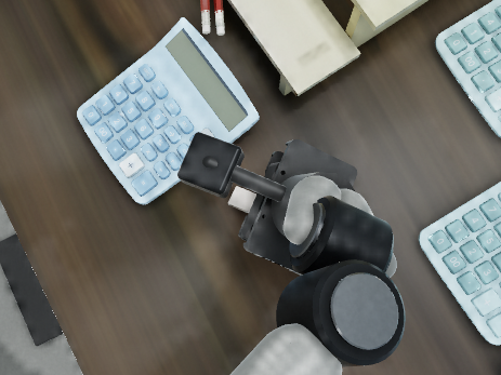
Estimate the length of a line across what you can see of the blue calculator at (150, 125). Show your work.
Physical size ≈ 15.3 cm
Edges: (105, 162), (226, 65)
Size in the image = √((226 - 105)² + (162 - 65)²) = 155 px
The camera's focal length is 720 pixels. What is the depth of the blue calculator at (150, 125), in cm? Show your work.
Distance from the camera = focal length × physical size / size in the image = 720 × 15.3 / 155 = 71.1 cm
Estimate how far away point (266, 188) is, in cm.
57.0
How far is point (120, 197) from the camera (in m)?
0.721
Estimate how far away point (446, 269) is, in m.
0.663
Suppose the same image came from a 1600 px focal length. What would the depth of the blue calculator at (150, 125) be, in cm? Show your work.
Distance from the camera = focal length × physical size / size in the image = 1600 × 15.3 / 155 = 157.9 cm
